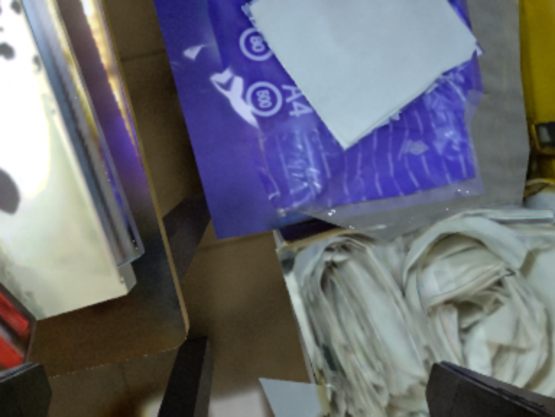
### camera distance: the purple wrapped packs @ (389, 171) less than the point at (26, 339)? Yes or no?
No.

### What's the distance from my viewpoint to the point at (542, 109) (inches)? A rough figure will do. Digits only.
32

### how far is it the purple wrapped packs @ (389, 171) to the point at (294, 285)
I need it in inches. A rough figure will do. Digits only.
7

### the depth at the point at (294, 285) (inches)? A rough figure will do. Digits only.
29

